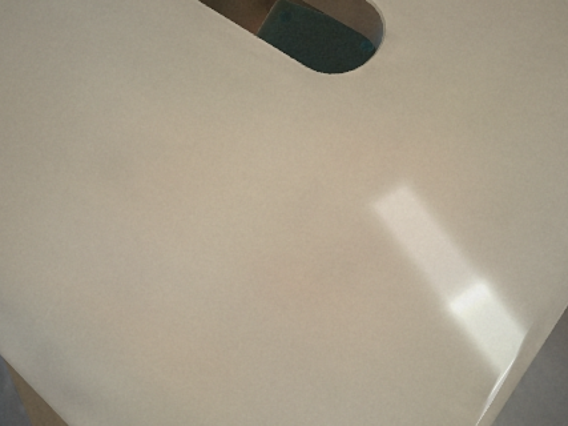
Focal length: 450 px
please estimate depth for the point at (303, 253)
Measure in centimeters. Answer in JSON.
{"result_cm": 6.8}

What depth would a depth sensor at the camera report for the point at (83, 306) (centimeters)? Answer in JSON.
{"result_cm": 6.9}

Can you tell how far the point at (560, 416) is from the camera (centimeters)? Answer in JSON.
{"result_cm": 15.5}

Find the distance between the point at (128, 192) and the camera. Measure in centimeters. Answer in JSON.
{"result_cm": 7.4}

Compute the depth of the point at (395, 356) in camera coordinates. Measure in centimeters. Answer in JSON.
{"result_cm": 6.2}

